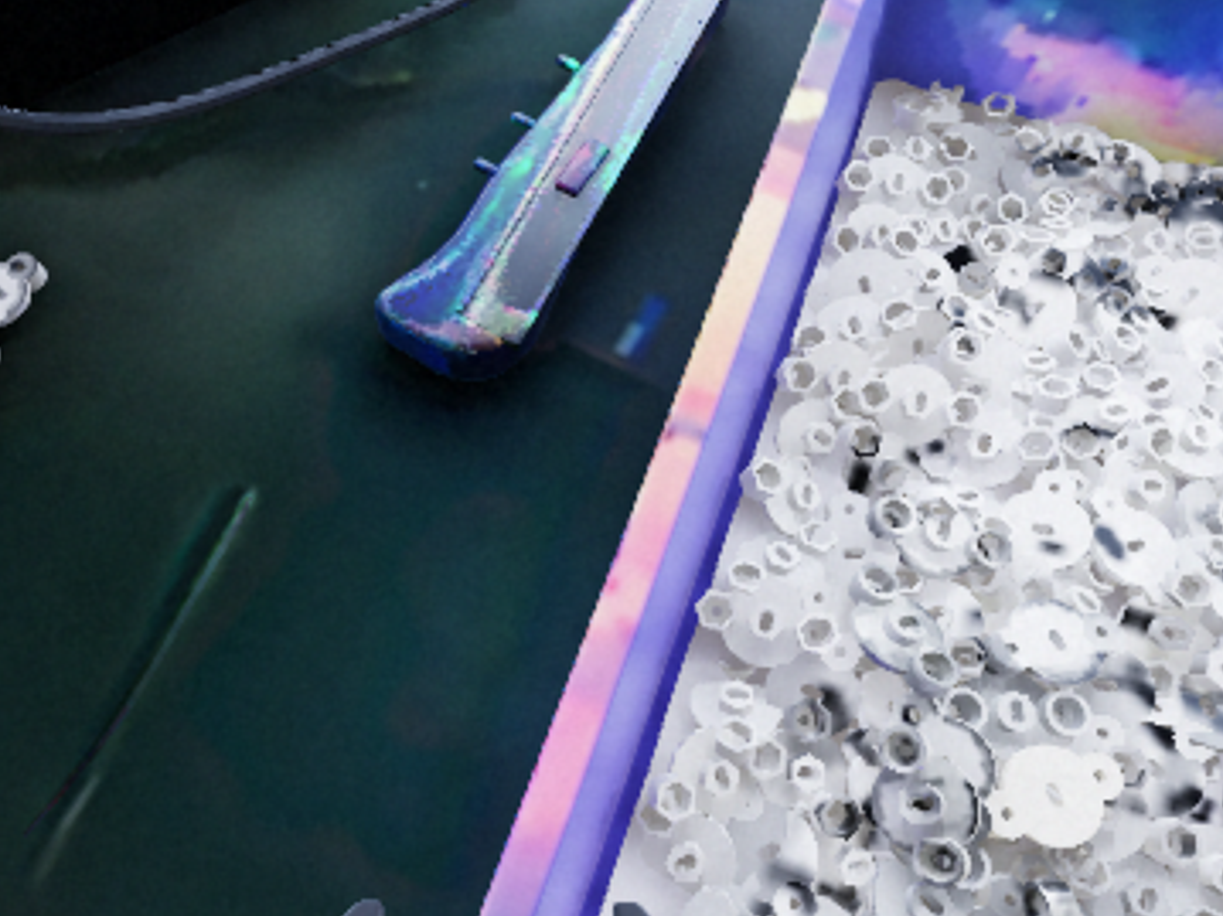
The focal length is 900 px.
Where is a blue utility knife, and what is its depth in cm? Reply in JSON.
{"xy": [458, 332], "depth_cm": 22.0}
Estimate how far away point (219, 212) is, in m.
0.251
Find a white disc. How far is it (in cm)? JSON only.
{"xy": [1030, 795], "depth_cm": 16.9}
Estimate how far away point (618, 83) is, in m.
0.243
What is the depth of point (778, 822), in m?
0.174
